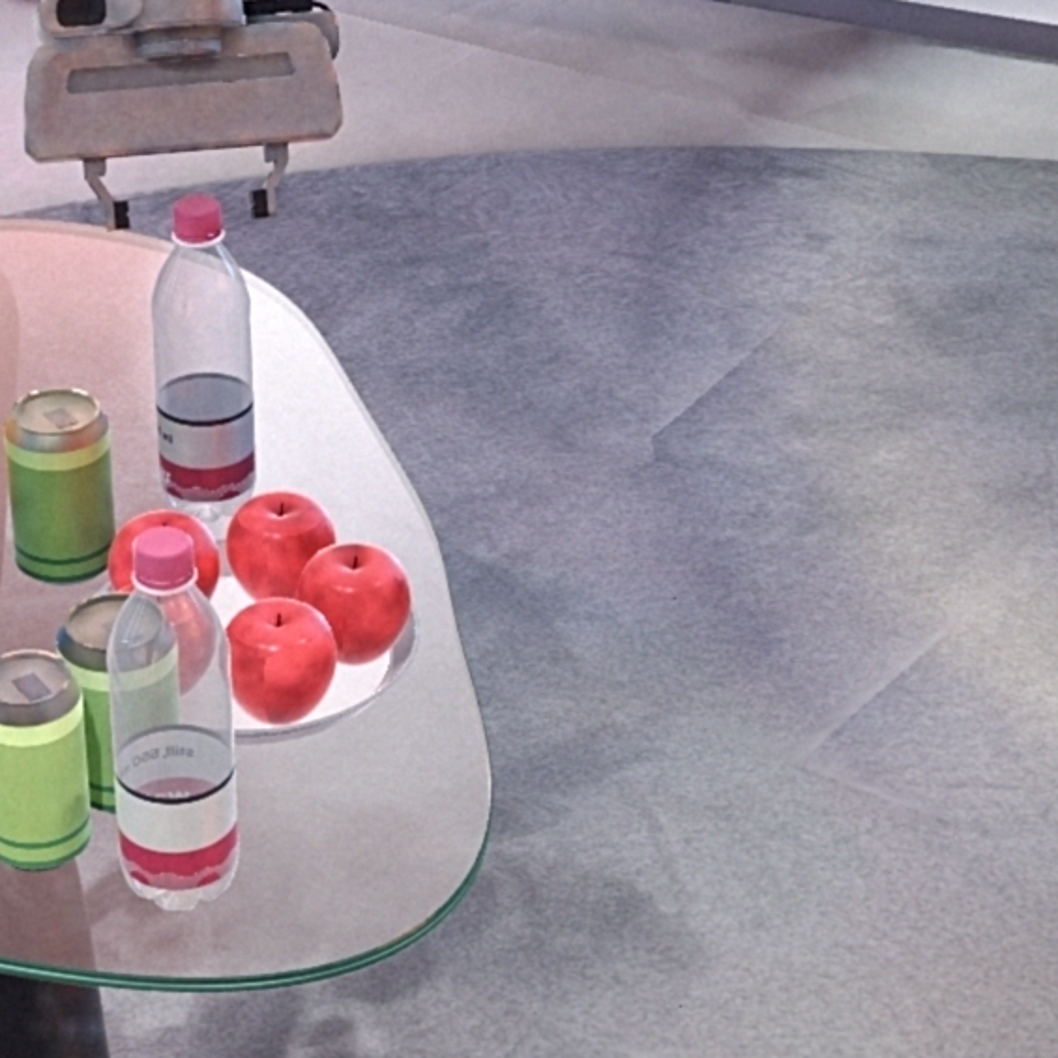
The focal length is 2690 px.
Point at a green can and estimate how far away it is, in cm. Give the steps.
Position in the image: (53, 794)
Edges: (23, 650), (40, 870)
Span in pixels = √((40 - 23)² + (870 - 650)²) = 221 px
Physical span ≈ 12.1 cm
Distance = focal length · physical span / span in pixels = 2690 · 12.1 / 221 = 147.3 cm
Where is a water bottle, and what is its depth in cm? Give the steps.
Position in the image: (214, 427)
Edges: (196, 195), (208, 522)
Span in pixels = √((208 - 196)² + (522 - 195)²) = 327 px
Physical span ≈ 22.2 cm
Distance = focal length · physical span / span in pixels = 2690 · 22.2 / 327 = 182.6 cm
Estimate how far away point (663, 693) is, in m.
2.25
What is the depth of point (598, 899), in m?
2.03
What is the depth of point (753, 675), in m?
2.27
